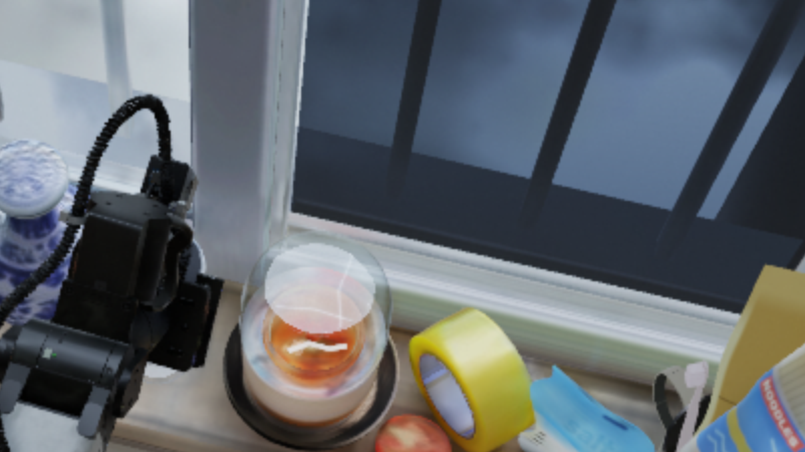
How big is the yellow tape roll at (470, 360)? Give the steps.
Physical span: about 11.1 cm
Opposite edges: (438, 321), (509, 439)
Apparent span = sqrt((509 - 438)^2 + (439 - 321)^2) = 138 px
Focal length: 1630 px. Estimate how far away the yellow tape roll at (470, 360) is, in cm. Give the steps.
Depth = focal length * physical span / apparent span = 1630 * 11.1 / 138 = 131.1 cm
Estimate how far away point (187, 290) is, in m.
1.160
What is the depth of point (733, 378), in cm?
126.7
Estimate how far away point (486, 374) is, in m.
1.293
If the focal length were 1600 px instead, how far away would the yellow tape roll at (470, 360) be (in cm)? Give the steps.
Depth = focal length * physical span / apparent span = 1600 * 11.1 / 138 = 128.7 cm
